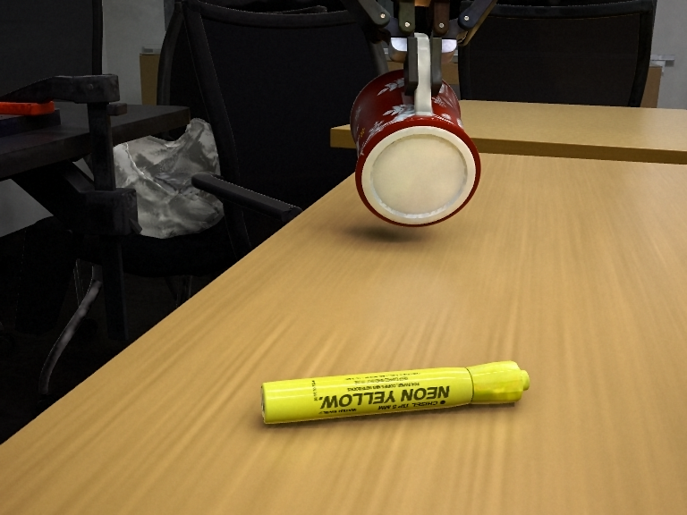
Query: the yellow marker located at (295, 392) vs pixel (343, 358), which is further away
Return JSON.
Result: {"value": "pixel (343, 358)"}
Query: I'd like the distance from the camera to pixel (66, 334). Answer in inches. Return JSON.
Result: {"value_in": 69.0}
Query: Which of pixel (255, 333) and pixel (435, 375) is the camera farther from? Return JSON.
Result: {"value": "pixel (255, 333)"}
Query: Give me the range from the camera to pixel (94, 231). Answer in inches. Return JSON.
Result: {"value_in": 23.2}
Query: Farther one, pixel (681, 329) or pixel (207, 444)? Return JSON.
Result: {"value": "pixel (681, 329)"}
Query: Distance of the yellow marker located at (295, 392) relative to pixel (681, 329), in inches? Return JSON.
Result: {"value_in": 9.6}
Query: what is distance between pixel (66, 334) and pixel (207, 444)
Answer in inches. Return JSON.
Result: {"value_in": 61.5}
